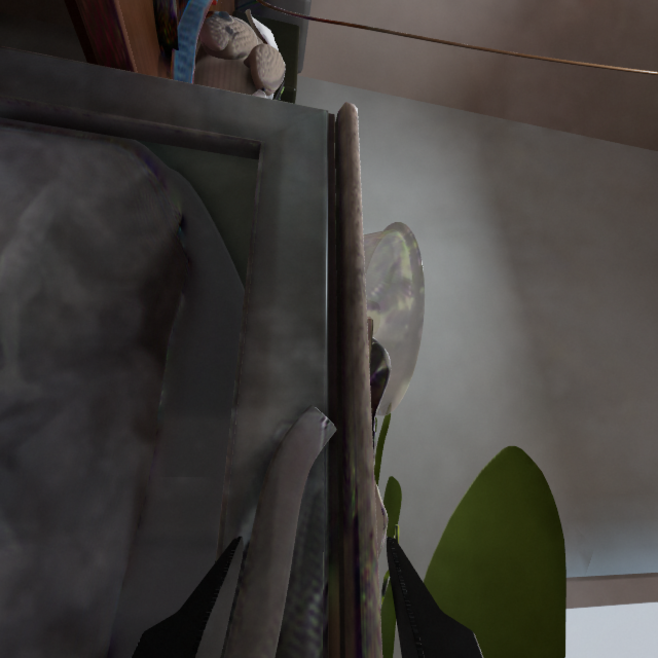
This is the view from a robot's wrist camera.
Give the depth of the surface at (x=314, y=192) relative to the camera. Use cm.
25.6 cm

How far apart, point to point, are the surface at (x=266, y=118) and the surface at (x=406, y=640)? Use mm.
311 mm

